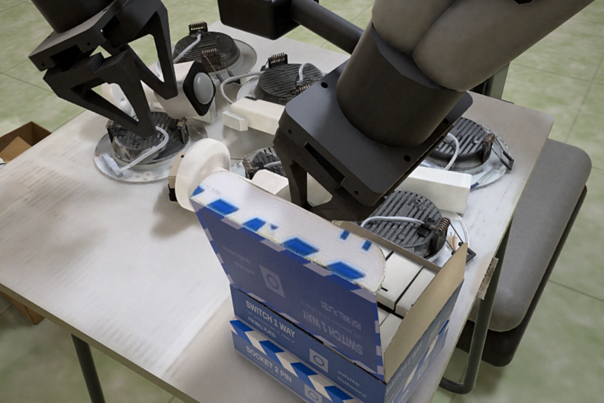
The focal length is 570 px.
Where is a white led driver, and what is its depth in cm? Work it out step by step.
Pixel: (241, 113)
Edge pixels: (249, 126), (256, 98)
Span in pixels = sqrt((256 - 249)^2 + (126 - 98)^2) = 29 px
Actual span: about 2.9 cm
Depth = focal length * actual span / span in pixels = 570 * 2.9 / 29 = 57.0 cm
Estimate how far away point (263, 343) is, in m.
0.381
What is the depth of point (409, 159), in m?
0.291
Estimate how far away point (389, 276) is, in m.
0.375
